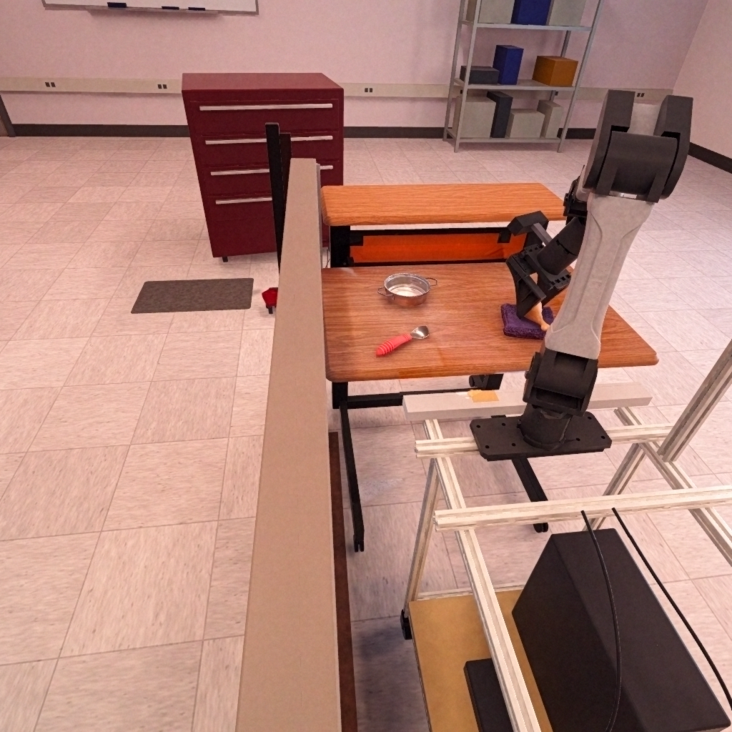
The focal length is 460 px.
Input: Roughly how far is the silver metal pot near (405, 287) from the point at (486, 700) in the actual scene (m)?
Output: 0.811 m.
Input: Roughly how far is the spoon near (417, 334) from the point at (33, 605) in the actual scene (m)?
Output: 1.098 m.
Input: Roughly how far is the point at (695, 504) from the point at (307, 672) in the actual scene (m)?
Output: 0.605 m.
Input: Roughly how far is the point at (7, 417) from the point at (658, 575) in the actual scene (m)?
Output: 2.020 m.
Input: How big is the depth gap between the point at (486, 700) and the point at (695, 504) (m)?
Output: 0.185 m.
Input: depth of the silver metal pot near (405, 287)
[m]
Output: 1.049 m.
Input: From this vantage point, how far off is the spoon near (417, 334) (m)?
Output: 0.906 m.
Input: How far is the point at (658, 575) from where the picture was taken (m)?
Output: 1.205 m.
